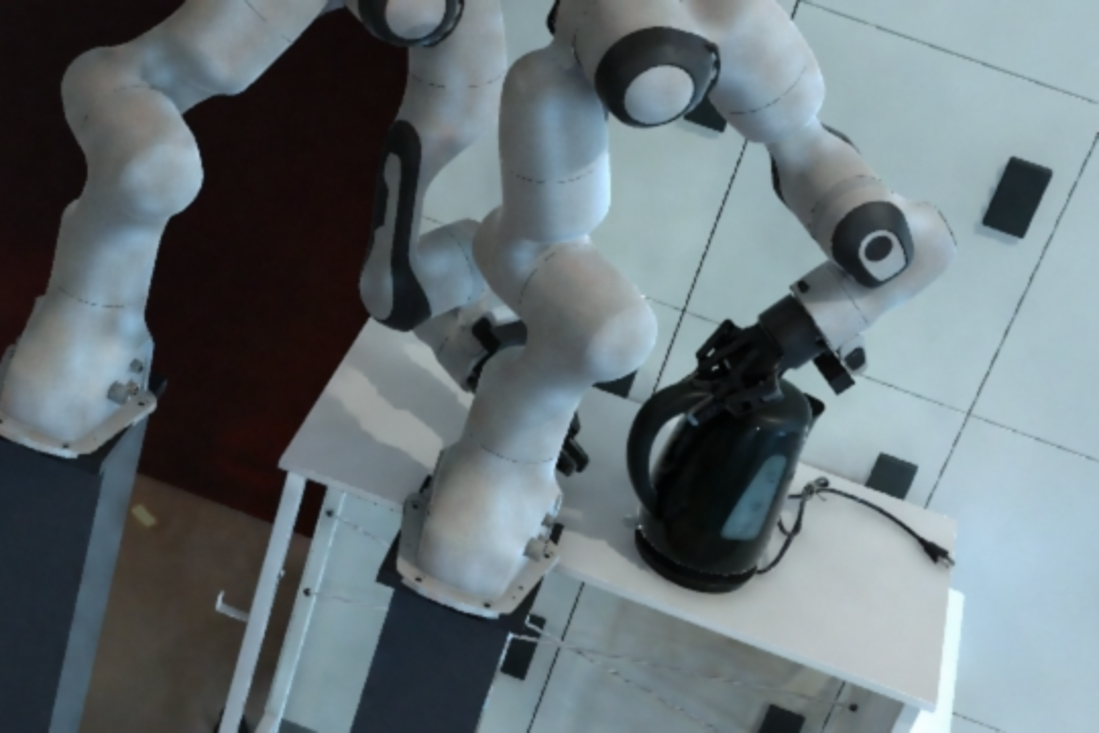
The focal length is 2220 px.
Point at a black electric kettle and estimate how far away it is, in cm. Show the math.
Pixel: (703, 528)
Edge pixels: (631, 429), (787, 494)
Apparent size = √((787 - 631)² + (494 - 429)²) = 169 px
Actual size ≈ 19.9 cm
Depth = focal length × actual size / apparent size = 2220 × 19.9 / 169 = 261.4 cm
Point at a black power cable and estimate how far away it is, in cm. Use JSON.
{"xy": [813, 491], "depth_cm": 274.8}
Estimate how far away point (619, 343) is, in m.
2.267
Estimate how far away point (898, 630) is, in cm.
260.5
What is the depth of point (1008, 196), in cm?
262.0
